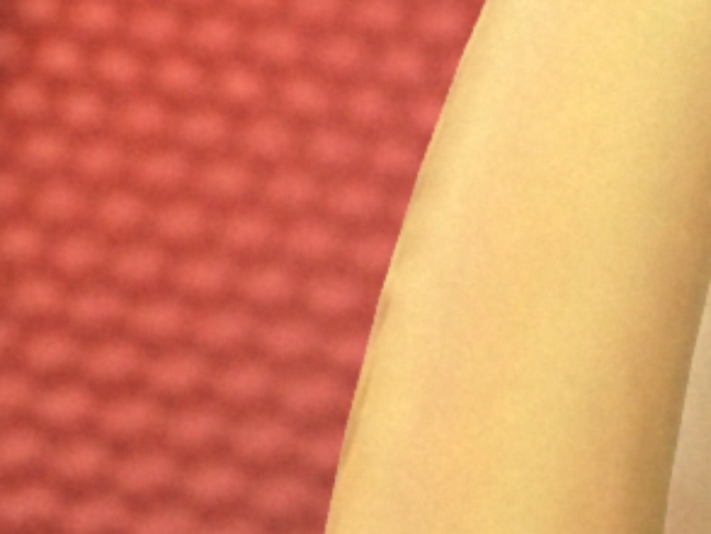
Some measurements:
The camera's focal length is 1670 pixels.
Operator: Depth comparison between the point at 163,275 and the point at 515,258: which is farther?
Robot: The point at 163,275
Operator: Identify whichever of the point at 394,95 and the point at 525,52 lies farther from the camera.
Robot: The point at 394,95
Operator: Is the separation between the point at 103,311 and the camera under 40 centimetres?
Robot: Yep
Operator: What distance separates the point at 66,226 from the camera?
Robot: Approximately 24.6 centimetres
